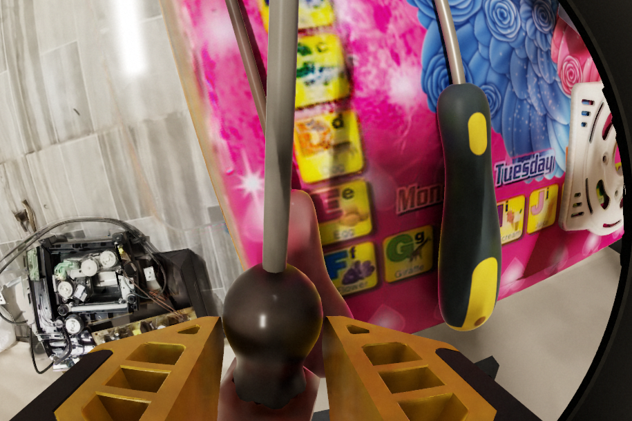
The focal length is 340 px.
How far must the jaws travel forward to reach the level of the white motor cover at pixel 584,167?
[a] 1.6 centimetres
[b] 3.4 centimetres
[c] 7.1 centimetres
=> c
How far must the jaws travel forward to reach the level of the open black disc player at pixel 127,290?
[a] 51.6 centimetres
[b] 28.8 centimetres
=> b
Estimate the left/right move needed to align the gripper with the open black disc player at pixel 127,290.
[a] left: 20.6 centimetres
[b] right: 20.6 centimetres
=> a
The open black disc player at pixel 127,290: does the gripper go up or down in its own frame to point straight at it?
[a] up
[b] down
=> b
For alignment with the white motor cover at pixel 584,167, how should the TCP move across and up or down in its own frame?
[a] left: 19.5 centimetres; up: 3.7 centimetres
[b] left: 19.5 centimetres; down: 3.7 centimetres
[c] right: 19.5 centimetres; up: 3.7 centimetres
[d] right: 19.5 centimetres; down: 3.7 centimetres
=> c
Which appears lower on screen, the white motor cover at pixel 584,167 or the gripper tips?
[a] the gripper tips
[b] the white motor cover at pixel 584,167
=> a
